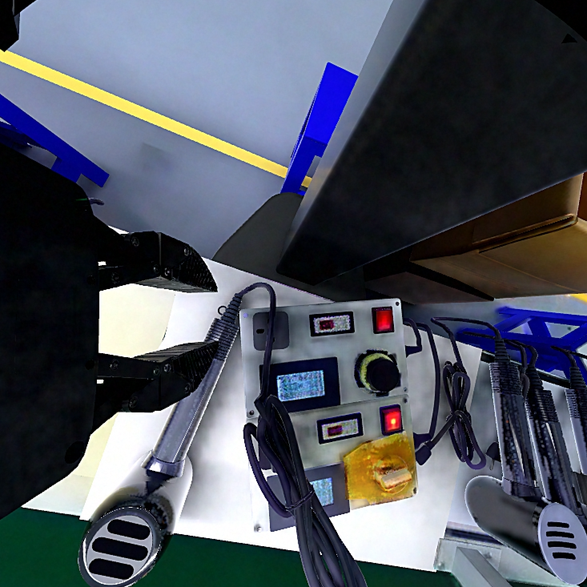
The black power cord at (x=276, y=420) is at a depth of 19.0 cm.
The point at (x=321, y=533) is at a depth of 15.5 cm.
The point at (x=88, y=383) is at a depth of 6.8 cm.
